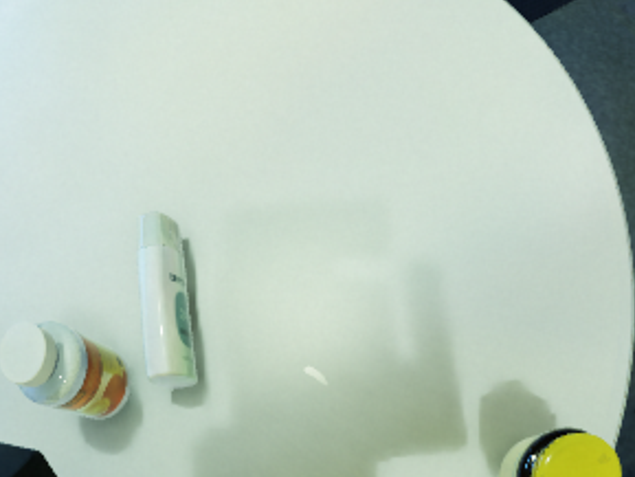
Quick one: the small bottle near <78, 370> nearer the lens than the point at <194, 23>? Write 1 for yes and 0 for no.
1
Quick one: the white container near <157, 319> nearer the lens than the point at <102, 31>? Write 1 for yes and 0 for no.
1
Quick one: the point at <148, 409> nearer the lens than the point at <258, 36>? Write 1 for yes and 0 for no.
1
Quick one: the point at <488, 361> nearer the lens than the point at <216, 62>? Write 1 for yes and 0 for no.
1
How far from the camera would you say the point at <293, 62> is?
0.479 m
How far apart are the point at <258, 36> and the white container near <157, 319> in real space, point to point?
0.292 m
Not the pixel distance, the real one: how far is the small bottle near <78, 370> from the point at <148, 409>?
0.074 m
